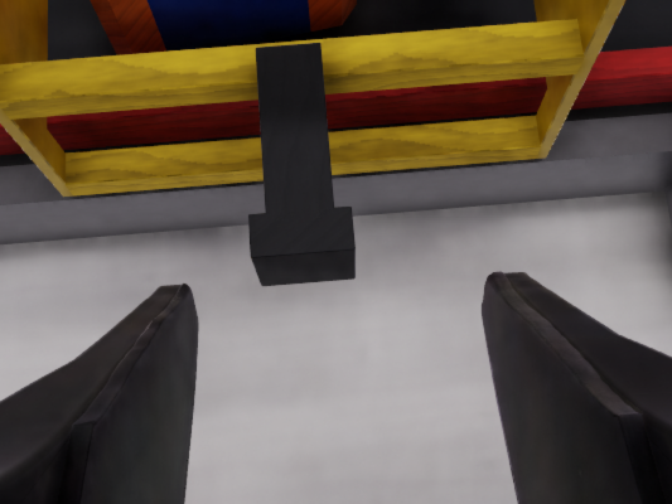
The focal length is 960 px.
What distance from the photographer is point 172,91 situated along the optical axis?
0.181 m

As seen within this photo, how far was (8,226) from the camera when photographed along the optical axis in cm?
24.6

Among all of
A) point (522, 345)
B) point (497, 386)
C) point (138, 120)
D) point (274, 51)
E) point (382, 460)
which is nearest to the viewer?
point (522, 345)

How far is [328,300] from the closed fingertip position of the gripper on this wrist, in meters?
0.108

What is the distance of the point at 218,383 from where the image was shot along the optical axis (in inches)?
9.80

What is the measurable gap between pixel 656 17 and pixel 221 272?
130mm

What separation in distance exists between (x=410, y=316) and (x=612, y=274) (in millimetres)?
55

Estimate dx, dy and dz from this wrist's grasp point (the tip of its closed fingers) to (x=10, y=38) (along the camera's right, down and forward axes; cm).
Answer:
(-6.6, -4.5, 4.3)

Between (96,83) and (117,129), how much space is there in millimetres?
45

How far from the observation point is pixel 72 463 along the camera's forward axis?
89 mm

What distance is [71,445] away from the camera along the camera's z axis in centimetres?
9.0

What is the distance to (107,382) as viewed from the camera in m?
0.105

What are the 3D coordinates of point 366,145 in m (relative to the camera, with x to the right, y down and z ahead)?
(0.007, -0.025, 0.223)

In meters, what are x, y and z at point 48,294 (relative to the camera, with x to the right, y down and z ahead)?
(-0.077, 0.011, 0.257)

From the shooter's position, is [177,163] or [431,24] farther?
[431,24]

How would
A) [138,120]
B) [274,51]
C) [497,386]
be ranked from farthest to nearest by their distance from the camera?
1. [138,120]
2. [274,51]
3. [497,386]

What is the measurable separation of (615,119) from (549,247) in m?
0.040

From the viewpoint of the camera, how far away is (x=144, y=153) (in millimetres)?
224

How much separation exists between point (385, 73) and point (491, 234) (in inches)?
3.52

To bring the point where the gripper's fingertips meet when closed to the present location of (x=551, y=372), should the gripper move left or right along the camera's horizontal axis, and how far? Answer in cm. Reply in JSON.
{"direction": "right", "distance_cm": 2.3}

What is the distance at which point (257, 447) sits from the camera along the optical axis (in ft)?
0.801

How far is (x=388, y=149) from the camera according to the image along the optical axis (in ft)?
0.731

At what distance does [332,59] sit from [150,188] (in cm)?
6.8

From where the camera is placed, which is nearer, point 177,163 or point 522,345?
point 522,345

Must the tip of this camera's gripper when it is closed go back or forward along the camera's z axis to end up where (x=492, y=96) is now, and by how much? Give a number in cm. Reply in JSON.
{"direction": "forward", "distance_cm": 7.7}

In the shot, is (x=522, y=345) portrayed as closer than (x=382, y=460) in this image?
Yes

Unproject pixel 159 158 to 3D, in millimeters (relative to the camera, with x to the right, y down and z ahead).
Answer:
(-41, -22, 223)
